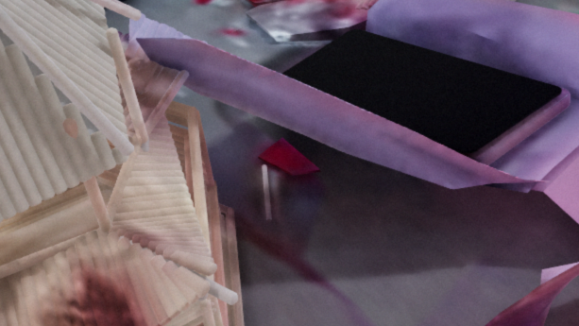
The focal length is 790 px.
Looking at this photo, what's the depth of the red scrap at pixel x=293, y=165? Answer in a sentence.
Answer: That's 48.3 centimetres.
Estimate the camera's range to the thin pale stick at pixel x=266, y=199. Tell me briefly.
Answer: Somewhere near 46.5 centimetres.
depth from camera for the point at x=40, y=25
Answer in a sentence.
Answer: That's 28.1 centimetres.
